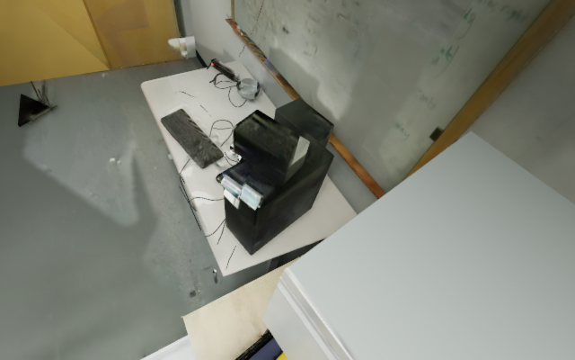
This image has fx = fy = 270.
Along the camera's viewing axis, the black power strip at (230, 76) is 6 ft out.
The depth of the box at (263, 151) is 3 ft.
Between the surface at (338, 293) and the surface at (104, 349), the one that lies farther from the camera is the surface at (104, 349).
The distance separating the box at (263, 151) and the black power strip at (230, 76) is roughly 4 ft.
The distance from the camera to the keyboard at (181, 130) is 5 ft.
